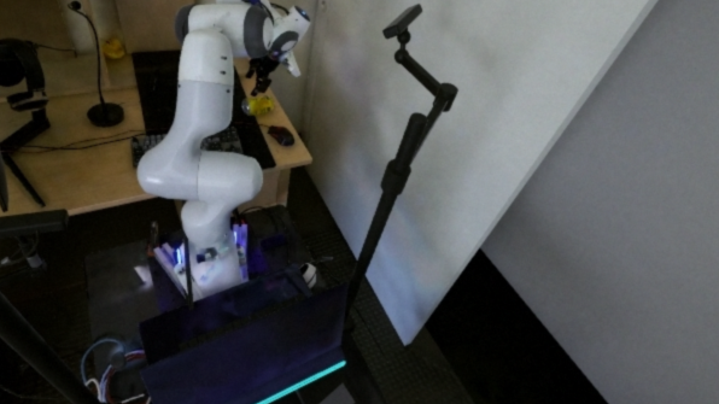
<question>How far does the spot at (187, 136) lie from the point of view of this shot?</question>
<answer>0.80 meters.</answer>
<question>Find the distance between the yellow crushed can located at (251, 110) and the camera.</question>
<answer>I'd estimate 1.56 meters.</answer>
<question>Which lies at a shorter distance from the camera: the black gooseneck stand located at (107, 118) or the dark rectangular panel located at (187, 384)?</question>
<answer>The dark rectangular panel, I think.</answer>
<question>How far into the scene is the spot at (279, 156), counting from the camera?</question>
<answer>Approximately 1.49 meters.</answer>
